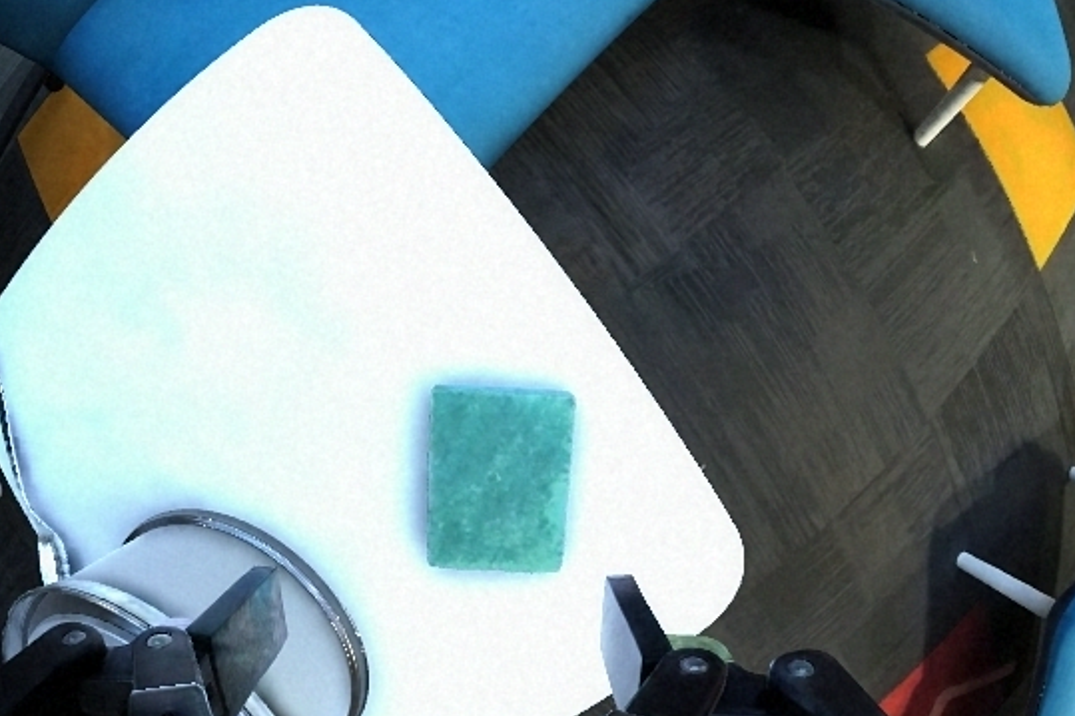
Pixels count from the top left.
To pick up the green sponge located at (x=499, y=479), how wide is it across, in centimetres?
approx. 6.0 cm
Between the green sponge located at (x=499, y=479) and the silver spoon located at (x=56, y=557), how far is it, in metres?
approx. 0.296 m
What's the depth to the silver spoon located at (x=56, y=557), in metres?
approx. 0.249 m
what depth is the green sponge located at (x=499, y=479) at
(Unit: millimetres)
approx. 222 mm
